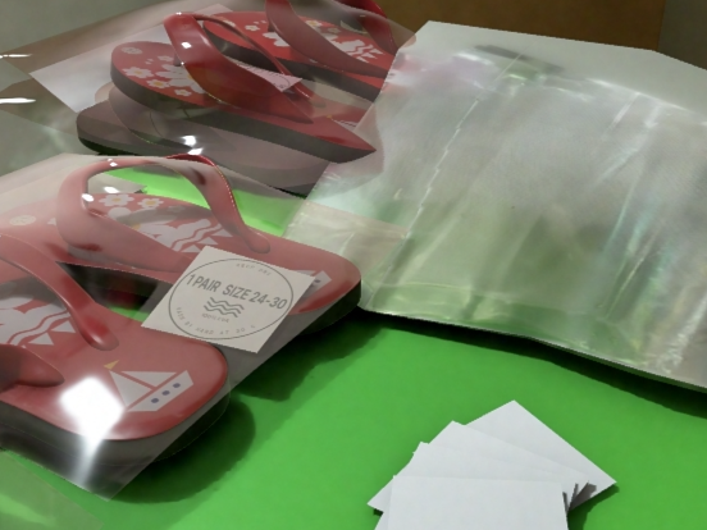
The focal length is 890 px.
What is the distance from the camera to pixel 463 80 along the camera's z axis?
48.6 centimetres

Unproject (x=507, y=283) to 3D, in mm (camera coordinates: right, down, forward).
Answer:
(60, 7, 347)

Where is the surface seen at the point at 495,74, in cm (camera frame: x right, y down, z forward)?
(7.9, -10.6, 50.1)

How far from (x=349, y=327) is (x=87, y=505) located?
0.408 feet

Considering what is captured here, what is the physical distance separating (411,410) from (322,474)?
0.044 meters

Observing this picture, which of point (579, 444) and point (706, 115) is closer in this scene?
point (579, 444)

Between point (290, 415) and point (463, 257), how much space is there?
10.6 cm

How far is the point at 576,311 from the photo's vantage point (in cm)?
32.9

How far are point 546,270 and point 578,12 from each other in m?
0.966

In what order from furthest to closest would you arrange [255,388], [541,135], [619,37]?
[619,37]
[541,135]
[255,388]

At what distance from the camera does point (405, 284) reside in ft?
1.176

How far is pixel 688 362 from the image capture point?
30.2cm

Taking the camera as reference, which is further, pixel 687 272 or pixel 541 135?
pixel 541 135

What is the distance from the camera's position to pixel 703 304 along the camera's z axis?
33.0cm

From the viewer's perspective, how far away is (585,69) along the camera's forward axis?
0.538 meters

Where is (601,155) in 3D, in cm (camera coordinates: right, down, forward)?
(11.5, -5.1, 41.4)

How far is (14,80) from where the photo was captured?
967 mm

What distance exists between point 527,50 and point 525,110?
0.402 feet

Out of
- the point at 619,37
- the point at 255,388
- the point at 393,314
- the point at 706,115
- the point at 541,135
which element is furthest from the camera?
the point at 619,37

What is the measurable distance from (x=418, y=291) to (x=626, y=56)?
314mm

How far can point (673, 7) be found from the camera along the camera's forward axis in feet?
5.168

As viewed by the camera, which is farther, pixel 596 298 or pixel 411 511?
pixel 596 298

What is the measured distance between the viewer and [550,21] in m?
1.237
